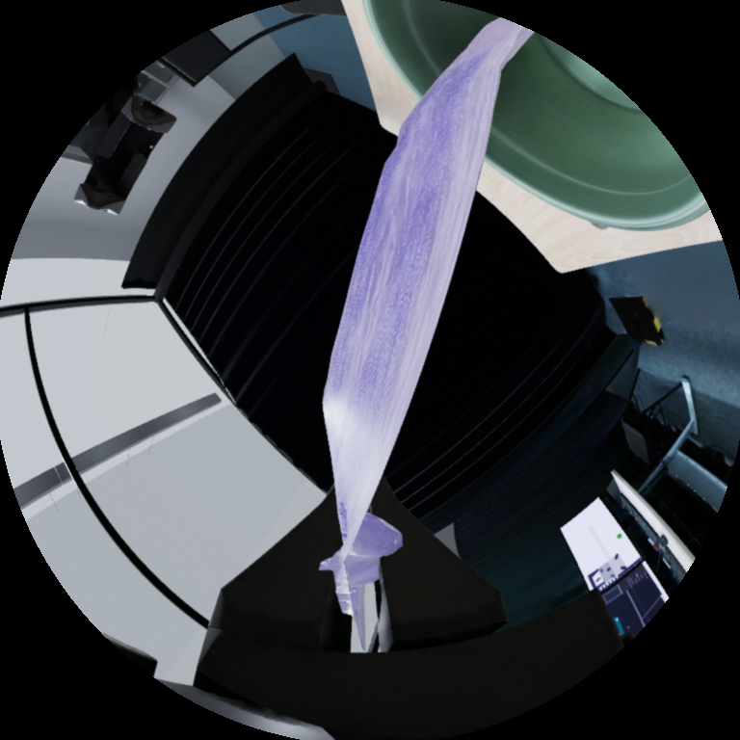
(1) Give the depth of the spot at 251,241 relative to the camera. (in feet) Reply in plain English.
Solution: Roughly 5 feet from the viewpoint.
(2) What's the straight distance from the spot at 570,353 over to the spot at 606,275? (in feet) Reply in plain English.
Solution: The distance is about 2 feet.
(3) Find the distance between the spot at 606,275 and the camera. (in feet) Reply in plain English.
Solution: Close to 3 feet.
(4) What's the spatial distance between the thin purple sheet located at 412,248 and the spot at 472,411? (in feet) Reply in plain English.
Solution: ~5 feet
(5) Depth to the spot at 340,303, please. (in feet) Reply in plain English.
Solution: About 4 feet.
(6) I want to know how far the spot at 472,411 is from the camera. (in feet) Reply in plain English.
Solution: Roughly 5 feet from the viewpoint.
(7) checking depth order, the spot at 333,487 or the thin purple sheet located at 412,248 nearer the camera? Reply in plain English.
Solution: The thin purple sheet located at 412,248, it seems.
